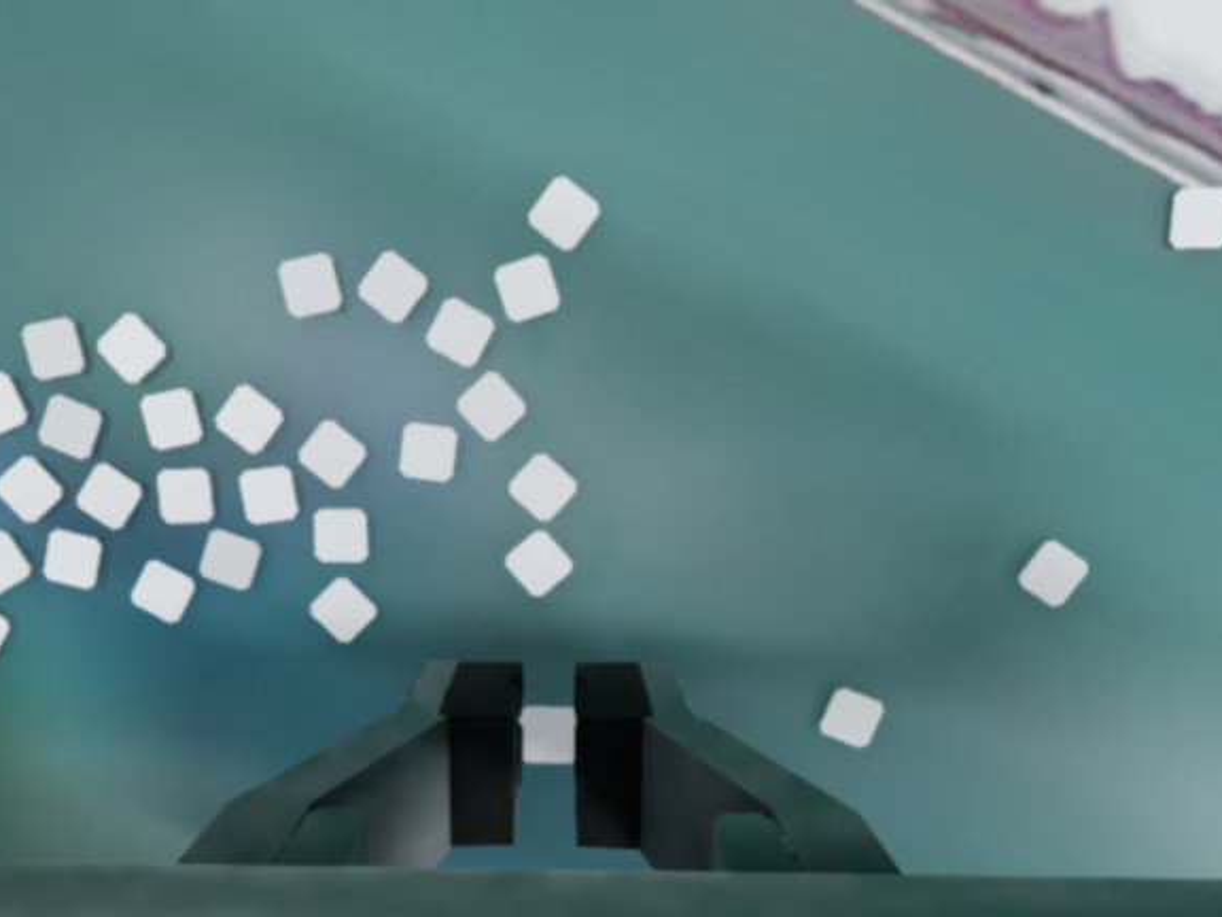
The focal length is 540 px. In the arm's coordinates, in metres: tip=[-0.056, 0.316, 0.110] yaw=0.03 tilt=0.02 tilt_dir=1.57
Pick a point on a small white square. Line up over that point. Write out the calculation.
Small white square: pixel (1203, 226)
Where the gripper would land: (551, 664)
Offset right in the image ≈ 0.107 m
Offset up in the image ≈ 0.077 m
Image right, in the arm's axes = (cos(yaw), sin(yaw)) = (cos(0.03), sin(0.03)) = (1.000, 0.030)
Image up, in the arm's axes = (-sin(yaw), cos(yaw)) = (-0.030, 1.000)
Move = offset right * image right + offset up * image up = 0.107 * (1.000, 0.030) + 0.077 * (-0.030, 1.000) = (0.105, 0.080) m
Target = tip + move = (-0.056, 0.316) + (0.105, 0.080) = (0.049, 0.396) m
Distance to move = sqrt(0.105^2 + 0.080^2) = 0.132 m
Lined up before moving (within 0.02 m)? 0.132 >= 0.02, so no
